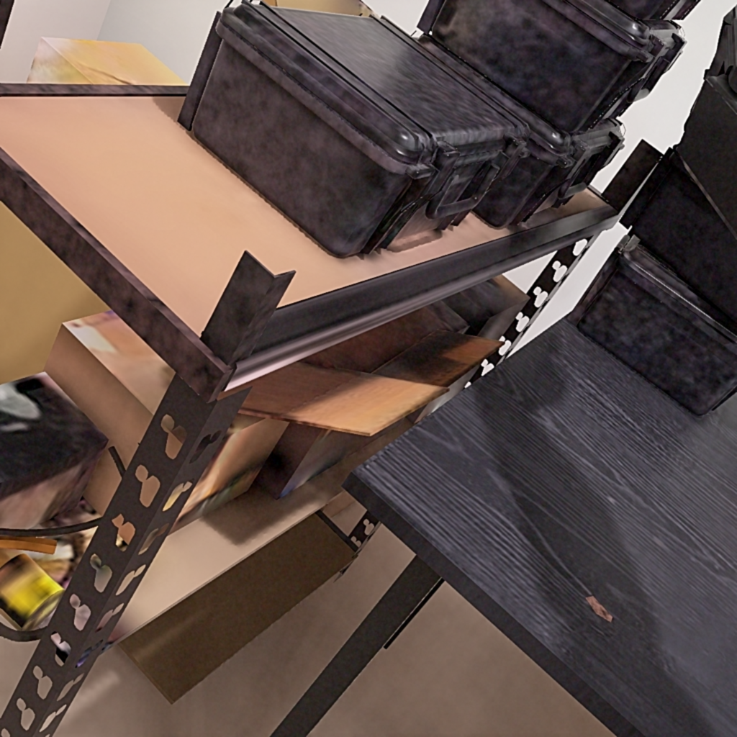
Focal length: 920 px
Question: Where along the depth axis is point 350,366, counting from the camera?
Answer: It's 1006 mm away.

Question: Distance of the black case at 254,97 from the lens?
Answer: The camera is 746 mm from the black case at 254,97.

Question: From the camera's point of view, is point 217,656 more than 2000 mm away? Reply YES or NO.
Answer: NO

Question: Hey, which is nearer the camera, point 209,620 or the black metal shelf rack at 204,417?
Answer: It looks like the black metal shelf rack at 204,417 is nearer.

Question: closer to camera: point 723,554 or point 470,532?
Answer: That would be point 470,532.

